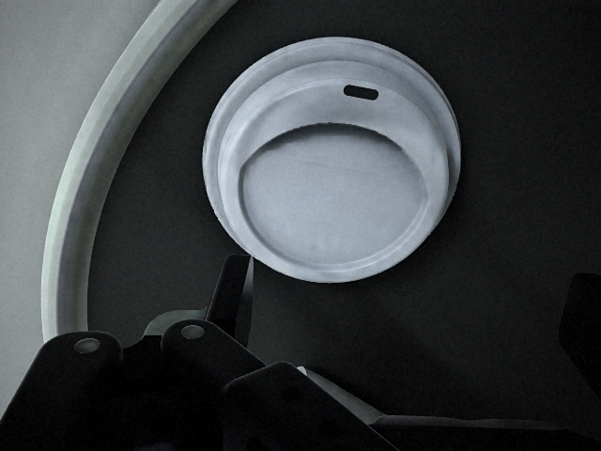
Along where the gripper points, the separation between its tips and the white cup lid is 0.03 m.
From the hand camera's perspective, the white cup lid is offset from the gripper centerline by 0.02 m up.
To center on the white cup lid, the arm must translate left.
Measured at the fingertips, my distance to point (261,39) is 0.09 m.
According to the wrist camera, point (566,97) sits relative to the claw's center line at 0.04 m up.
